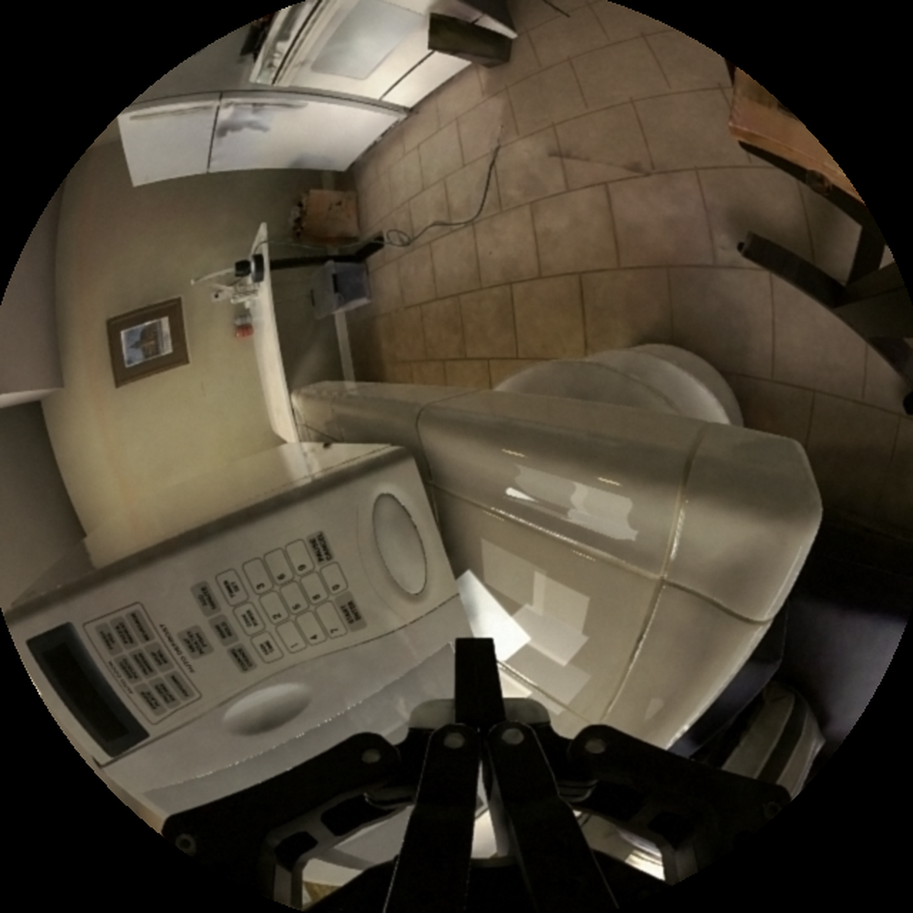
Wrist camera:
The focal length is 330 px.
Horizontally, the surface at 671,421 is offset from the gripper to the right.
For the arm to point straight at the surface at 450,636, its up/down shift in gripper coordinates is 2.5 inches down.
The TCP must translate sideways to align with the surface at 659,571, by 3.0 inches right.
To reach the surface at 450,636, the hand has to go left.
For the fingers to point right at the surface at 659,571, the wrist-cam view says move up.
